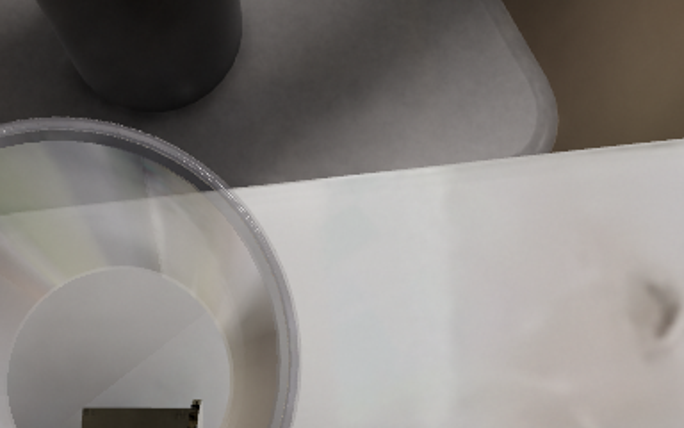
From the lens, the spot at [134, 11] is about 29 in away.
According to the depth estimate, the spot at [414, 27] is 38 in from the camera.
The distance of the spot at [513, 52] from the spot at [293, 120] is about 7 in.
